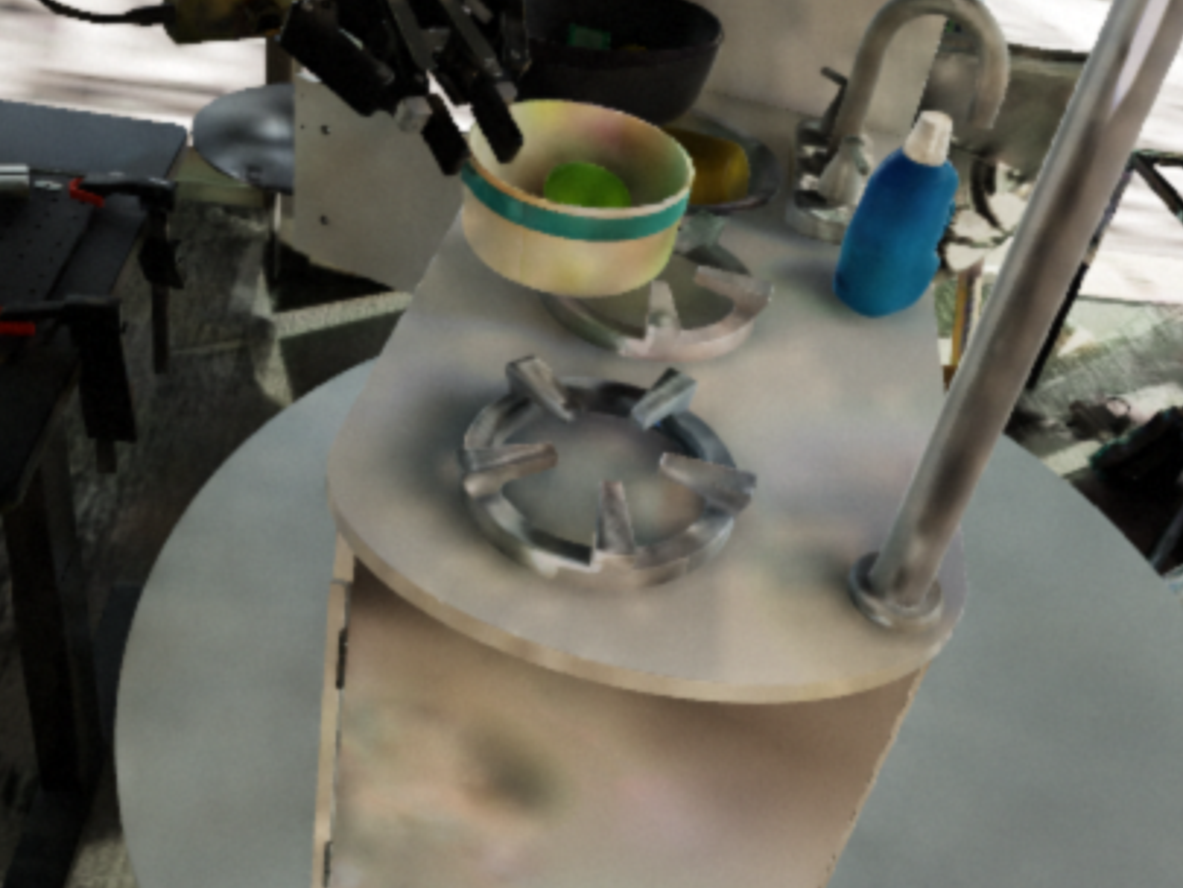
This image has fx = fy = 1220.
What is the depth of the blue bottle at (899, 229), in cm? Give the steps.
Actual span ≈ 10.1 cm
Endpoints: (864, 317), (926, 163)
Apparent span = sqrt((926 - 864)^2 + (317 - 163)^2) = 166 px
Distance = focal length * actual span / apparent span = 1220 * 10.1 / 166 = 74.2 cm
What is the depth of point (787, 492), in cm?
59.8
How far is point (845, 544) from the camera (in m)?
0.576
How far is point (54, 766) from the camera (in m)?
1.479
